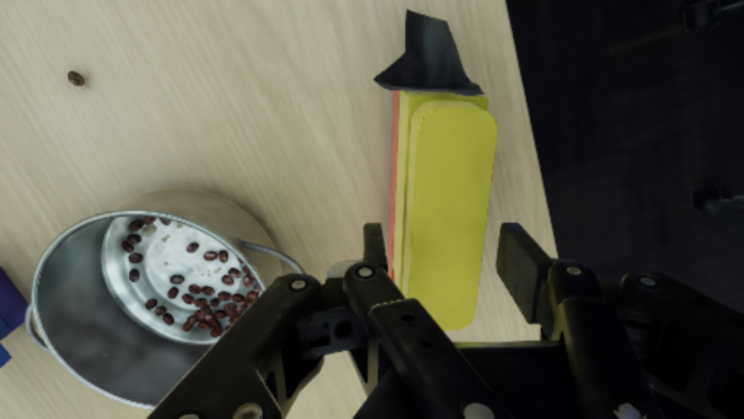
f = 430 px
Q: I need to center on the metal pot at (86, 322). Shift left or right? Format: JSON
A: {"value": "left"}
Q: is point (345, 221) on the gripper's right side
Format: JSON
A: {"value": false}
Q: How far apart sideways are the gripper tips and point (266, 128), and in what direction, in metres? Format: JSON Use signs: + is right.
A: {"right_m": -0.084}
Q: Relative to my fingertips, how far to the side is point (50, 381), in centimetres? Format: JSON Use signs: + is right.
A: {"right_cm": -25.0}
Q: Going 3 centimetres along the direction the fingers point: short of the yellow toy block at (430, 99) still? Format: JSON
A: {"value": false}
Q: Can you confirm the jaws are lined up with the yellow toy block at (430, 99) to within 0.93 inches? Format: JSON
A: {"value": false}
